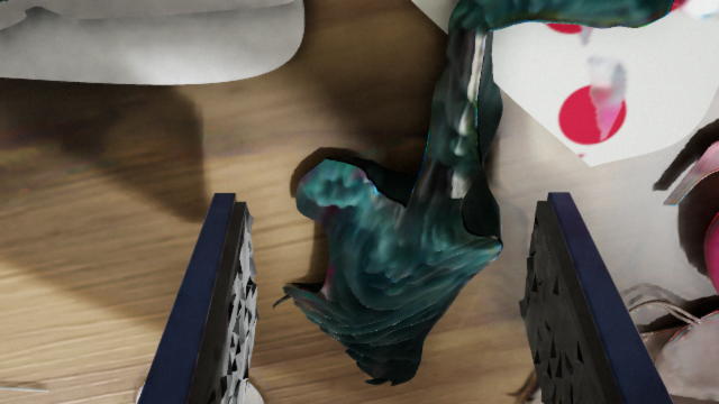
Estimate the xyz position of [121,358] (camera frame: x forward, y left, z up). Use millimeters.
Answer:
(188, 54, -36)

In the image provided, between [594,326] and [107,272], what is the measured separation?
105 mm

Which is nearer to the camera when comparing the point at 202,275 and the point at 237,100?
the point at 202,275

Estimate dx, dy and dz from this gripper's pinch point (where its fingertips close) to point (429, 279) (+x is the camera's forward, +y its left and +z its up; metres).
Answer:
(0.017, -0.008, -0.006)

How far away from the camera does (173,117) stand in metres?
0.15

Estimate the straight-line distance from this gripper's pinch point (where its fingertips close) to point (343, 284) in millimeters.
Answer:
21

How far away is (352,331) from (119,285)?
0.05 metres

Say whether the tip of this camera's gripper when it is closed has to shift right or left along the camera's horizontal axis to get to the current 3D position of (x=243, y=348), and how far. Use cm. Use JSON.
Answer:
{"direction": "left", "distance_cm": 2.4}

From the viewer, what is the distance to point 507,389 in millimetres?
193

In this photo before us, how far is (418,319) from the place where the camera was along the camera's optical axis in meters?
0.17

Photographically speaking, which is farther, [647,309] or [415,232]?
[647,309]

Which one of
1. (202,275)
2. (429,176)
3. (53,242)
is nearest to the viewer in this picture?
(202,275)

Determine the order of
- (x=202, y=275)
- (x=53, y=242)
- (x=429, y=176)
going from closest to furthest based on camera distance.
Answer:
(x=202, y=275), (x=429, y=176), (x=53, y=242)

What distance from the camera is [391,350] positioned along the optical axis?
0.597ft

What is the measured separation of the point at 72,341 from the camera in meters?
0.18

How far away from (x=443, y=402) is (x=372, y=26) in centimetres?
9.4

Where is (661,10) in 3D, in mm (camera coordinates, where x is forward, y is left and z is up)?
(138, -50, 32)

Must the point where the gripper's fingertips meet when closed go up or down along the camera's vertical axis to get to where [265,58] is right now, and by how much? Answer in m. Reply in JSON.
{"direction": "up", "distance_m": 0.035}

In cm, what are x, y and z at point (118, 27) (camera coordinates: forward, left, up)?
(14.0, 4.1, 3.0)

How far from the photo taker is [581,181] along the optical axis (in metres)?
0.16

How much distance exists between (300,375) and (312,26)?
84 mm

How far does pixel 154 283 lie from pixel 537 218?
0.08 m

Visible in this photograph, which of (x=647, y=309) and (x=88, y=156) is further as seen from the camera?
(x=647, y=309)

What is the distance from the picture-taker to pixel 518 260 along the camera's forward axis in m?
0.17

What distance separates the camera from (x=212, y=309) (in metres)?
0.12

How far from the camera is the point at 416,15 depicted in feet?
0.47

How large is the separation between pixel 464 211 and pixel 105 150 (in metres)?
0.07
